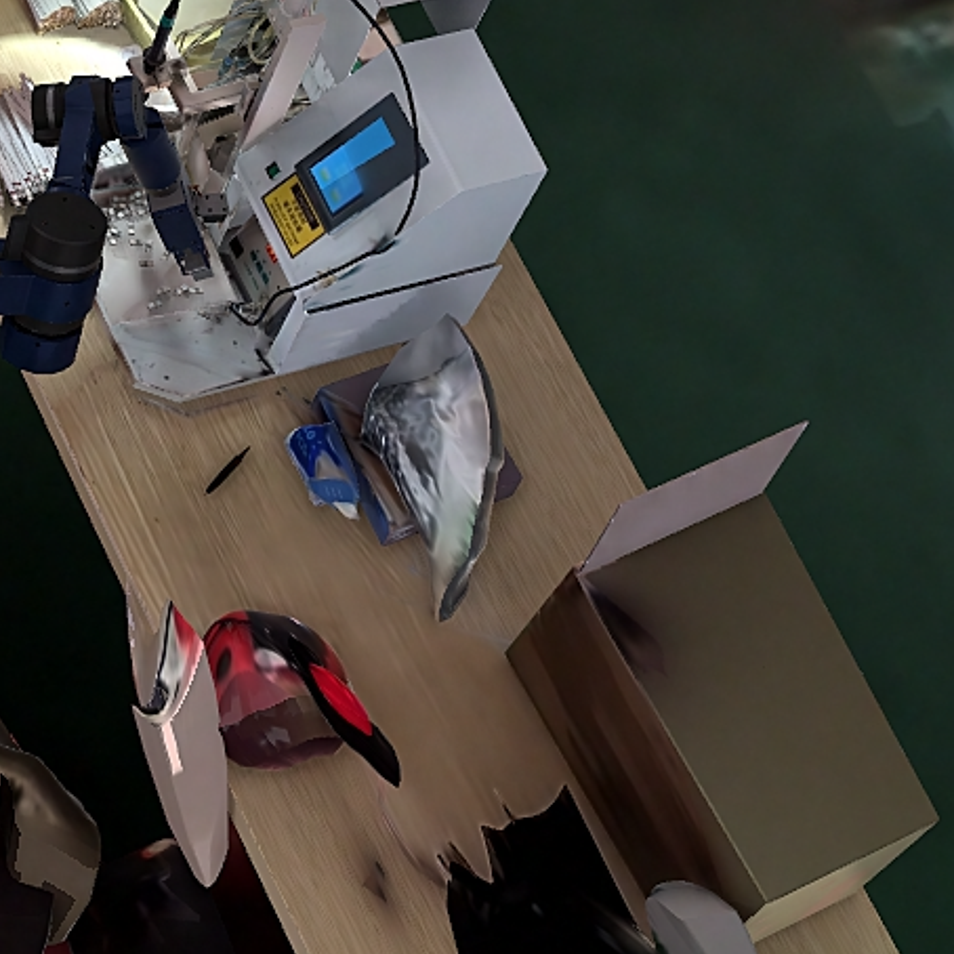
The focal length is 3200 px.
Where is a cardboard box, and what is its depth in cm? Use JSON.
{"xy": [719, 768], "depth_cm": 315.8}
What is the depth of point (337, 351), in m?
3.481
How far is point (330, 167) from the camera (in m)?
3.340
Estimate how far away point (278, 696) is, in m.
3.206
